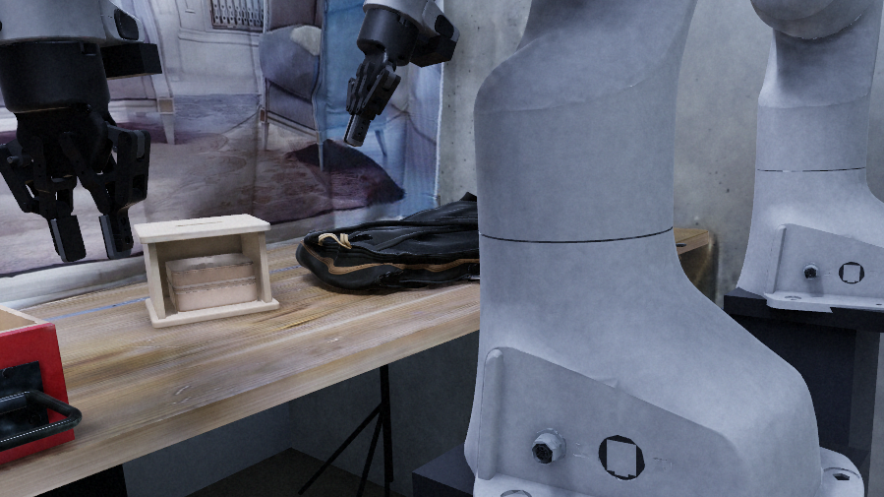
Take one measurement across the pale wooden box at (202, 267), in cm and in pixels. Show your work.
Real size ≈ 14.2 cm
Edges: (147, 276), (267, 258)
Apparent size = √((267 - 147)² + (276 - 258)²) = 121 px
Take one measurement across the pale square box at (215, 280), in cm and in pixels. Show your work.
Real size ≈ 10.3 cm
Edges: (169, 287), (255, 276)
Apparent size = √((255 - 169)² + (287 - 276)²) = 87 px
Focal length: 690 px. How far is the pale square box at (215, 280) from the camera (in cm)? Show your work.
Distance from the camera = focal length · real size / apparent size = 690 · 10.3 / 87 = 81.7 cm
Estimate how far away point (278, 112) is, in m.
1.298
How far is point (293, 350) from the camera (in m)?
0.708
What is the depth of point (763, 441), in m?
0.313
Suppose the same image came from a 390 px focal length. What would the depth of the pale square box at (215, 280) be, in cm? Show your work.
Distance from the camera = focal length · real size / apparent size = 390 · 10.3 / 87 = 46.2 cm
